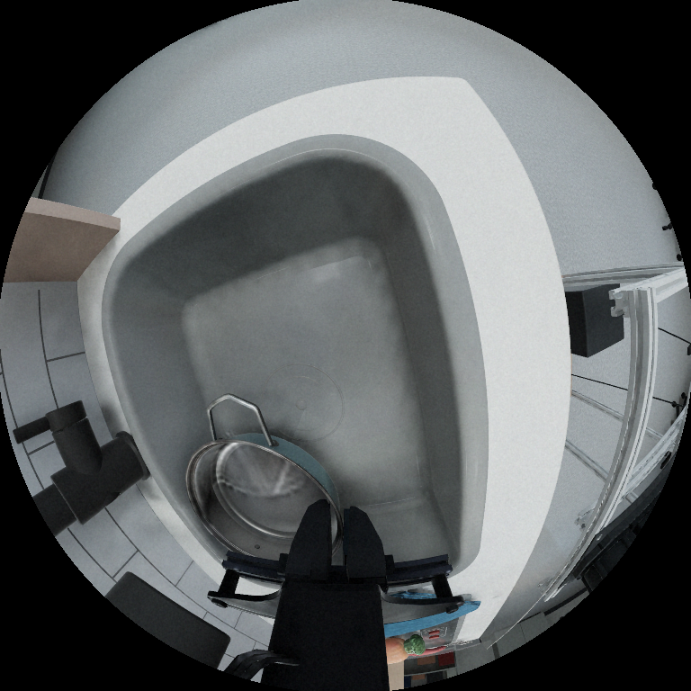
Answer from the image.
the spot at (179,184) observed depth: 76 mm
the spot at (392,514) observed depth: 149 mm
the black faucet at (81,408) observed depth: 71 mm
